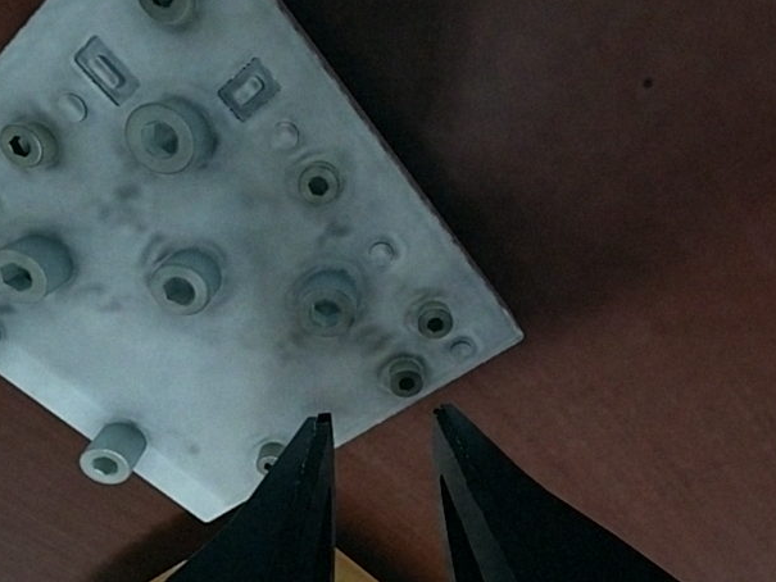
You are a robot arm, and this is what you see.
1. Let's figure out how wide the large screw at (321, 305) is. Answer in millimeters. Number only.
12
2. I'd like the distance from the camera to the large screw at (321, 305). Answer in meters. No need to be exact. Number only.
0.09
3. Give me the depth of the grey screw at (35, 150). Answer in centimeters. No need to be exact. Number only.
8
